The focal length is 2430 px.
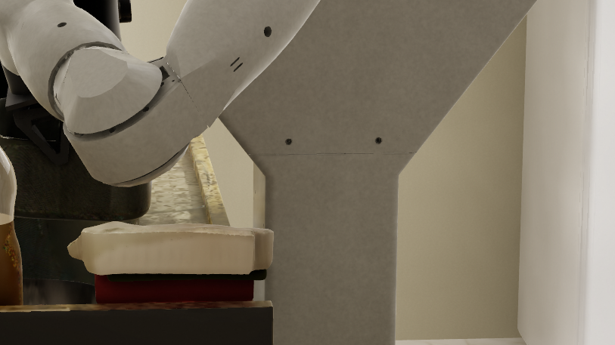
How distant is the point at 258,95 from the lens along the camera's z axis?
2787mm

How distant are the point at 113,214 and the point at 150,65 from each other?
1.668 feet

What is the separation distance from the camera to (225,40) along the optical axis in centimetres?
238.0

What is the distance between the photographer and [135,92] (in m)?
2.336

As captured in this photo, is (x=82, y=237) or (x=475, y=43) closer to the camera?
(x=82, y=237)

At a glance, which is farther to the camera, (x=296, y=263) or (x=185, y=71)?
(x=296, y=263)

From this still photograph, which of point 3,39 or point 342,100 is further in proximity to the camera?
point 342,100

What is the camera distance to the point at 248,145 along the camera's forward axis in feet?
9.183

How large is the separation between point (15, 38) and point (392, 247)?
0.547m

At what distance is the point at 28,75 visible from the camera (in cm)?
250.8

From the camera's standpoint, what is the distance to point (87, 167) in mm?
2382

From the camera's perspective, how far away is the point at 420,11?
2785 millimetres

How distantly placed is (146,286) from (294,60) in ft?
1.740

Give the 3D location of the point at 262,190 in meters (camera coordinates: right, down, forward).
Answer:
(-0.053, 0.021, 2.862)

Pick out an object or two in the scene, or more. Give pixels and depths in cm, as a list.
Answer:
- white folded cloth (226,241): 230.2 cm

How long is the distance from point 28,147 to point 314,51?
353 mm

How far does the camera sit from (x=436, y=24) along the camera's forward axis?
2790 mm

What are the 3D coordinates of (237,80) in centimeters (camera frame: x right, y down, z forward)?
(-6.9, -9.1, 239.0)
